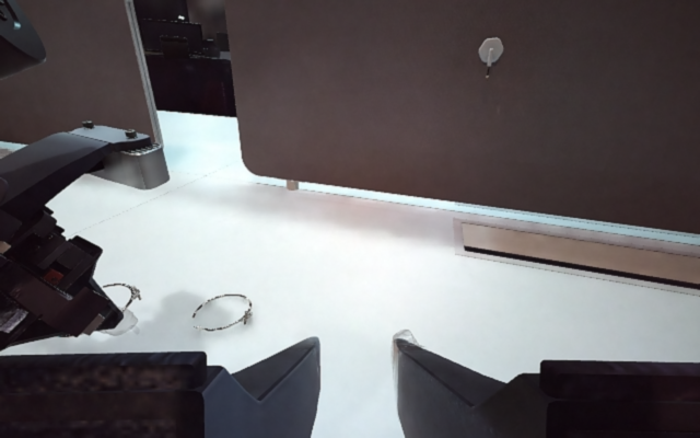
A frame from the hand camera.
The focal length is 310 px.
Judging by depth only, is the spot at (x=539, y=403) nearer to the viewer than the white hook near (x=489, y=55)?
yes
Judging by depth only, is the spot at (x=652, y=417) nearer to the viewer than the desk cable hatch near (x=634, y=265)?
yes
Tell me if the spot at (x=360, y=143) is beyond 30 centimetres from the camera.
yes
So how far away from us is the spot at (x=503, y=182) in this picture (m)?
0.503
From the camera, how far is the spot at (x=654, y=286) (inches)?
14.8
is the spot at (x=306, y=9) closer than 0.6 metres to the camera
yes
